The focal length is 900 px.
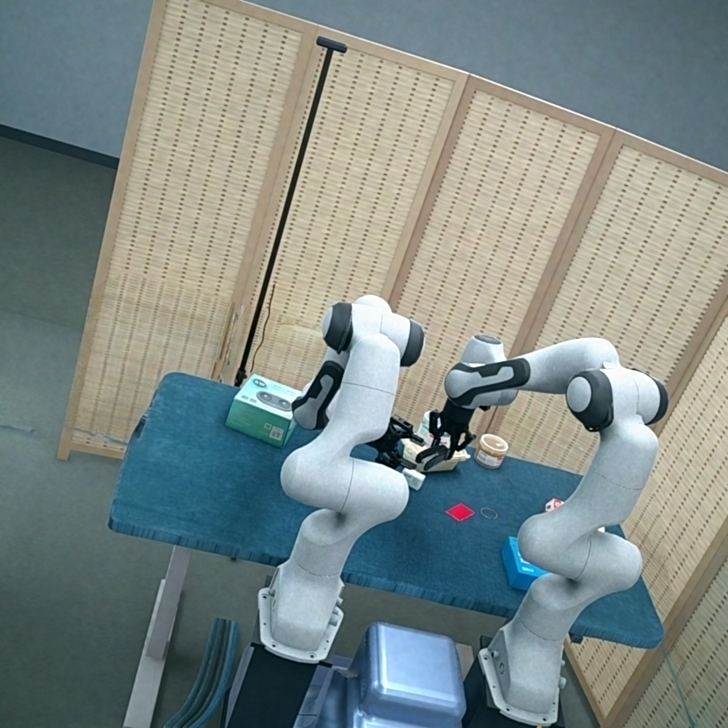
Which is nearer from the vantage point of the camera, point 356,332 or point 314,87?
point 356,332

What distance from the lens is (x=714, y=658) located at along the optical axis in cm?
252.1

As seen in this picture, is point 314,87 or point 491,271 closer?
point 314,87

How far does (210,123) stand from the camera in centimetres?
281.3

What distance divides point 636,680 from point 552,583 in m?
1.141

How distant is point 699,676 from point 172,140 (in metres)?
2.244

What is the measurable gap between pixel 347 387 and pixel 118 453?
71.40 inches

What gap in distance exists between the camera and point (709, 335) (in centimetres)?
275.1

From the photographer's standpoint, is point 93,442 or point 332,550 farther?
point 93,442

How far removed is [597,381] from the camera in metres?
1.692

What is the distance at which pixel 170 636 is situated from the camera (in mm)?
2713

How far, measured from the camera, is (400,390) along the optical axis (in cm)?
322.9

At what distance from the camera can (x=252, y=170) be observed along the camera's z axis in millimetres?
2888

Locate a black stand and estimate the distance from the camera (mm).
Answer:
[336,47], 2531 mm

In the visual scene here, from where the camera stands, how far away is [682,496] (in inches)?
107.71

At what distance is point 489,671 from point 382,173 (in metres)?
1.628

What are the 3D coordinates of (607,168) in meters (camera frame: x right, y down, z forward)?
(0.746, -0.601, 2.759)

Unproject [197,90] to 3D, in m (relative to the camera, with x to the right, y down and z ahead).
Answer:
(-0.513, -0.842, 2.765)
